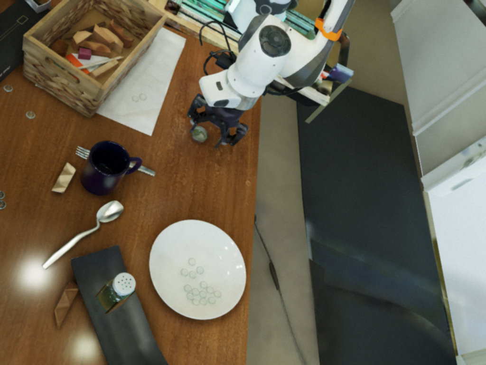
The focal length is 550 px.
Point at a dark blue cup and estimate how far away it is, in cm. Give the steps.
Pixel: (109, 170)
Edge pixels: (92, 193), (122, 146)
Size in pixels = sqrt((122 - 92)**2 + (193 - 146)**2) = 56 px
Actual size ~ 11.8 cm
Depth = focal length * actual size / size in pixels = 550 * 11.8 / 56 = 115.9 cm
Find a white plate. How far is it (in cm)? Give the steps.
Pixel: (180, 241)
Edge pixels: (160, 232), (234, 306)
Size in pixels = sqrt((234 - 160)**2 + (306 - 232)**2) = 105 px
Actual size ~ 21.9 cm
Depth = focal length * actual size / size in pixels = 550 * 21.9 / 105 = 114.7 cm
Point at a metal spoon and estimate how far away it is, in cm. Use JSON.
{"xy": [113, 208], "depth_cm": 116.2}
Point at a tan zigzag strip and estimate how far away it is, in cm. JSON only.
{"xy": [64, 176], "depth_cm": 113.0}
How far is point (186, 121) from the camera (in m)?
1.37
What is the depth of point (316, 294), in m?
2.27
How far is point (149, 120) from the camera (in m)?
1.31
